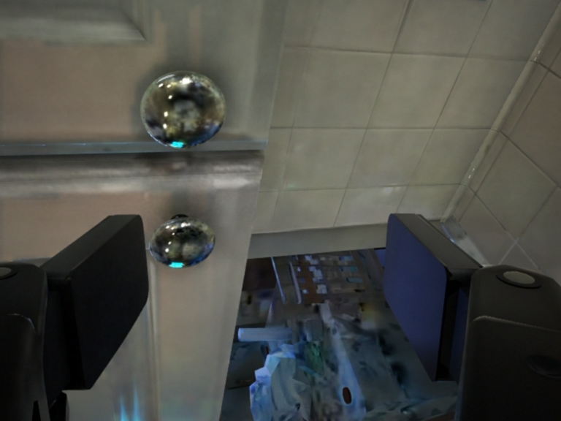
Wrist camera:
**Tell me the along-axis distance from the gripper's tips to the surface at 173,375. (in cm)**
20.4

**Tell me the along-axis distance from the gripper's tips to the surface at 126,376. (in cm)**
19.7

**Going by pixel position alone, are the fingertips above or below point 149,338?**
above

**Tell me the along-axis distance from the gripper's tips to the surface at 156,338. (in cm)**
17.5

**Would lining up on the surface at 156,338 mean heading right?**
no

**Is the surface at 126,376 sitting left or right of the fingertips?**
left

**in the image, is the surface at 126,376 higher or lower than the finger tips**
lower

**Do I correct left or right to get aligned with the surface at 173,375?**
left

